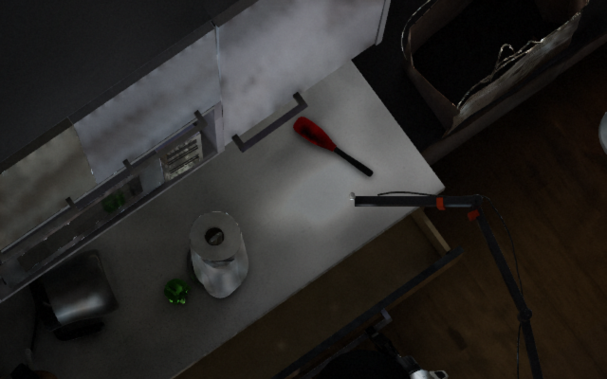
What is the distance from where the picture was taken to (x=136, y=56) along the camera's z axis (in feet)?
10.748

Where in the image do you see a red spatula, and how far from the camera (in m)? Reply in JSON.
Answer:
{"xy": [315, 136], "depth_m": 4.691}

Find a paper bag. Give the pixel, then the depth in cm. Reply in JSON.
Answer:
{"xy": [563, 12], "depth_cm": 511.0}

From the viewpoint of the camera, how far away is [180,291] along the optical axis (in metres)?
4.568

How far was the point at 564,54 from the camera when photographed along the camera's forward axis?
206.12 inches

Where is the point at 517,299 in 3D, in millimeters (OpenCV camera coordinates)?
(456, 236, 4214)

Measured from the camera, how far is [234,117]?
13.118 ft

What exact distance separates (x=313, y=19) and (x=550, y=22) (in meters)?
1.688

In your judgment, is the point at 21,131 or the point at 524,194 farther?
the point at 524,194

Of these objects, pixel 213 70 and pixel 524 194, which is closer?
pixel 213 70

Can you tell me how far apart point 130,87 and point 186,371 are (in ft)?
5.246

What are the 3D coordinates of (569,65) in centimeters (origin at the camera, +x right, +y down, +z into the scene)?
(76.1, -35.4, 565.1)

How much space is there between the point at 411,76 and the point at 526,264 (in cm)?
76.7

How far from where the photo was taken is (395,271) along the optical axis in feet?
15.803

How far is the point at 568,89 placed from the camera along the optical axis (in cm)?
568.8

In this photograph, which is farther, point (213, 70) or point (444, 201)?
point (444, 201)

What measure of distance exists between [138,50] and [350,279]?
5.391 feet

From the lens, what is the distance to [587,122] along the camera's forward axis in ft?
18.601

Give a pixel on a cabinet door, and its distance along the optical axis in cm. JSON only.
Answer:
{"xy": [109, 117], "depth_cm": 335.5}

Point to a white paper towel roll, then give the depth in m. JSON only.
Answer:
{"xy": [228, 273], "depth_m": 4.414}

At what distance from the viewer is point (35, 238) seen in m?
3.657
